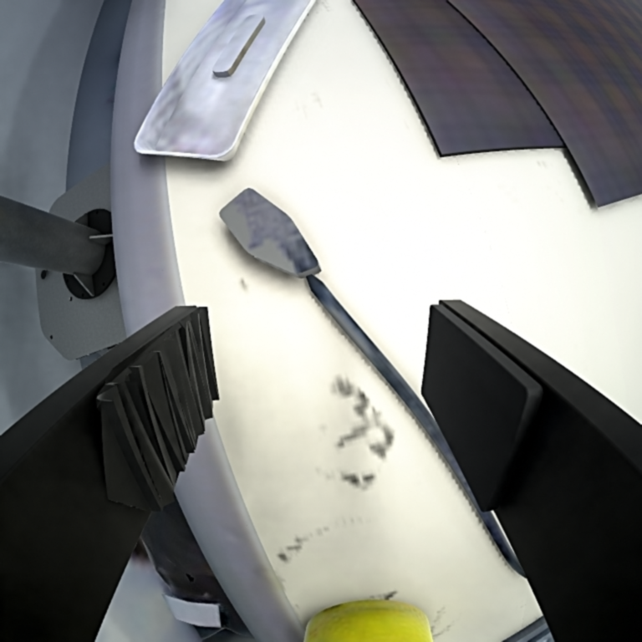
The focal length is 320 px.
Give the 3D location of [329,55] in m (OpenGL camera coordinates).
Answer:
(0.006, 0.192, -0.173)

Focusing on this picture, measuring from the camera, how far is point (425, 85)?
0.534 ft

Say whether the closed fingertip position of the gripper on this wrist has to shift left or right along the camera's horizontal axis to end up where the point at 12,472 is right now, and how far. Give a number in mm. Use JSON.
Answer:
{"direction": "left", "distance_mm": 32}

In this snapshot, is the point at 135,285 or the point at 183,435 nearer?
the point at 183,435

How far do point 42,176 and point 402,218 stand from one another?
1.582m

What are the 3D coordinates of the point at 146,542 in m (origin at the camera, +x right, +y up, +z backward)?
(-0.697, -0.885, -0.918)

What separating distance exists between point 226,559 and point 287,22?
41.5 centimetres

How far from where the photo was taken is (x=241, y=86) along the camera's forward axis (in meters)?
0.176

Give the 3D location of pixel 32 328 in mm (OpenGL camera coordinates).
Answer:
(-1054, -26, -819)

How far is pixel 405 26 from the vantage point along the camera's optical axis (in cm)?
16.4

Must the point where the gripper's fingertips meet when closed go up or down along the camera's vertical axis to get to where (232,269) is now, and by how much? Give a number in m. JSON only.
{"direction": "up", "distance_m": 0.039}

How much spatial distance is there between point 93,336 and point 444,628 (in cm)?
90.2

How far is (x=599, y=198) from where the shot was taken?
0.488ft

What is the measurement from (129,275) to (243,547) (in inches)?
7.93

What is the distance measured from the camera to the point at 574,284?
6.20 inches

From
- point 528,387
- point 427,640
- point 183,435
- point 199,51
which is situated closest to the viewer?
point 528,387

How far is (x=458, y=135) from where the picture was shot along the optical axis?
0.161 m

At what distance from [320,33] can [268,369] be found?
9.88 inches

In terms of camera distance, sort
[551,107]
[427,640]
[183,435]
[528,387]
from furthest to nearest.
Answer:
1. [551,107]
2. [427,640]
3. [183,435]
4. [528,387]

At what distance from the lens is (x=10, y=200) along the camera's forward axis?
0.377 m

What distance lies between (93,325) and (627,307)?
3.207 ft

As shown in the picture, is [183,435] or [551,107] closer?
[183,435]

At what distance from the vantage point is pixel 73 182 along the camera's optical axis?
106.4cm

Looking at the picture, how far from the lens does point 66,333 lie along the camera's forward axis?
69.7 cm

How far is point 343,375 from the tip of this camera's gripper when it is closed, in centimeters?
9.0

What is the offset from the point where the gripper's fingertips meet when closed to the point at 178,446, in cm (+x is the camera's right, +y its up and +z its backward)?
(-2.9, -1.7, 2.7)
